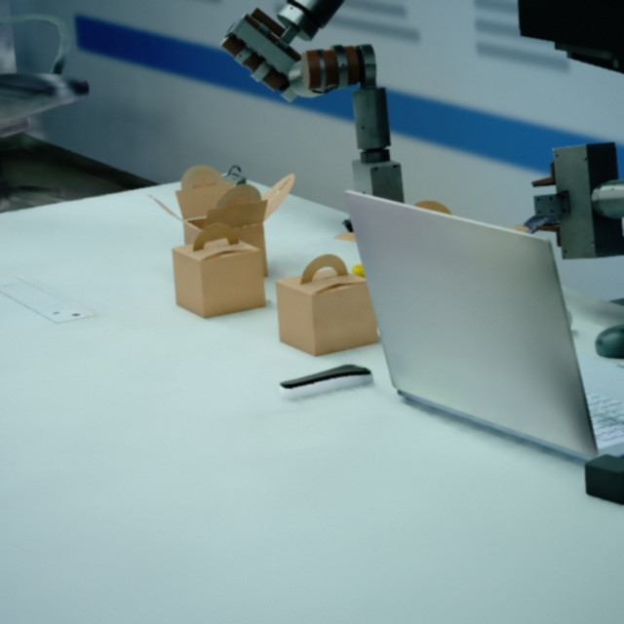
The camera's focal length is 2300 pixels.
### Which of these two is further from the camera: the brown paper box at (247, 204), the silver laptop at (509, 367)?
The brown paper box

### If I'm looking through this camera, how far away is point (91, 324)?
3.17 m

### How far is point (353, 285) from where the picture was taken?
2.95 m

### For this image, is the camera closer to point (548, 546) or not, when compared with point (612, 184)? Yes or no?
Yes

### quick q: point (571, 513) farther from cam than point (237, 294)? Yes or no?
No

